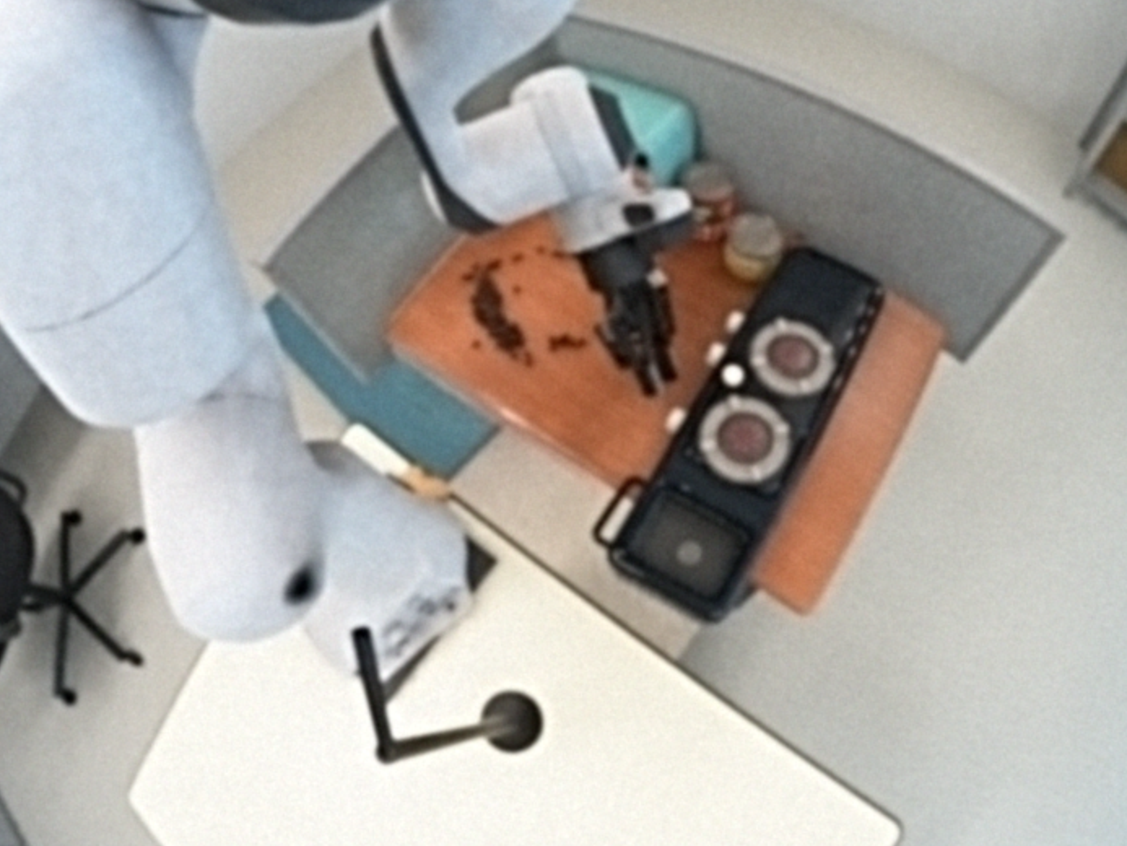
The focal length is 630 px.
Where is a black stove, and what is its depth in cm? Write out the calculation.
Location: (805, 322)
Edges: (694, 397), (809, 464)
Apparent size = √((809 − 694)² + (464 − 397)²) = 133 px
True size ≈ 13.7 cm
Distance = focal length × true size ÷ apparent size = 630 × 13.7 ÷ 133 = 64.9 cm
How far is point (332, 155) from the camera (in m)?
1.894
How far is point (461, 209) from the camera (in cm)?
45.7
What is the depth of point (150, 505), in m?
0.295
